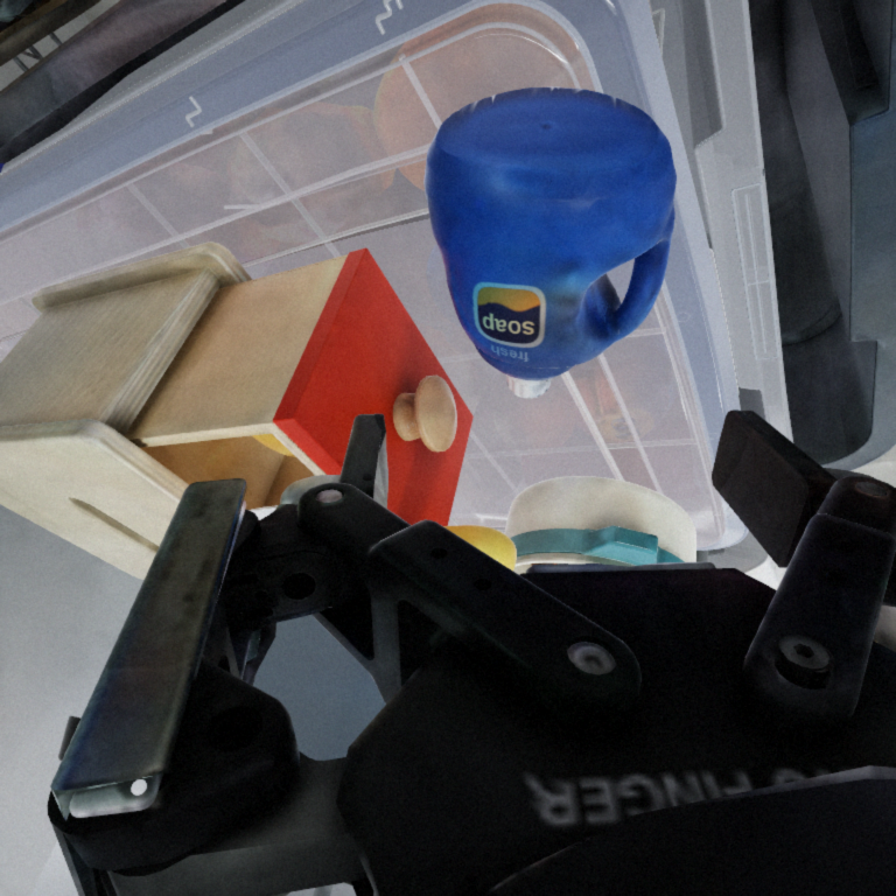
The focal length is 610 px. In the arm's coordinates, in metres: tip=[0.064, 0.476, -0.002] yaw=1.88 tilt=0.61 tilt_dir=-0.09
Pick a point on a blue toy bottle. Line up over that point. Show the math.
Blue toy bottle: pixel (520, 181)
Going straight down, the gripper lands at: (570, 293)
Offset right in the picture ~ -0.020 m
Offset up in the picture ~ 0.039 m
Picture right, in the arm's axes = (cos(yaw), sin(yaw)) = (cos(1.88), sin(1.88)) = (-0.304, 0.953)
Picture up, in the arm's axes = (-sin(yaw), cos(yaw)) = (-0.953, -0.304)
Move = offset right * picture right + offset up * picture up = -0.020 * (-0.304, 0.953) + 0.039 * (-0.953, -0.304) = (-0.031, -0.031) m
Target = tip + move = (0.064, 0.476) + (-0.031, -0.031) = (0.033, 0.445) m
Length of the move = sqrt((-0.031)**2 + (-0.031)**2) = 0.044 m
Lined up before the move (within 0.02 m)? 0.044 >= 0.02, so no
